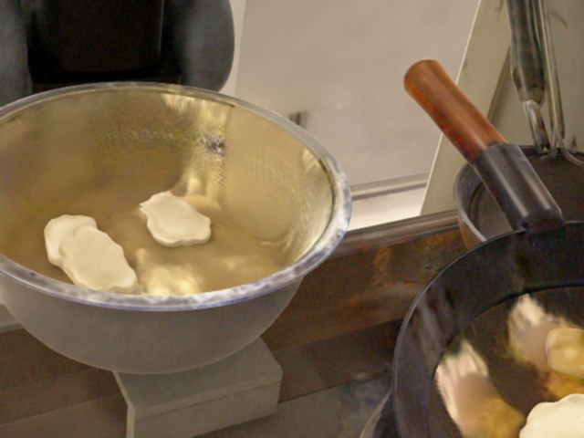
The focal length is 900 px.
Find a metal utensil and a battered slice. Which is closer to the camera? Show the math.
Metal utensil: at (520, 57), depth ≈ 93.6 cm
Battered slice: at (90, 248), depth ≈ 69.1 cm
Depths: 69.1 < 93.6
Closer: battered slice
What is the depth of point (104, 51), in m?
0.900
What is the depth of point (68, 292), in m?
0.548
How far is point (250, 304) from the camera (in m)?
0.609
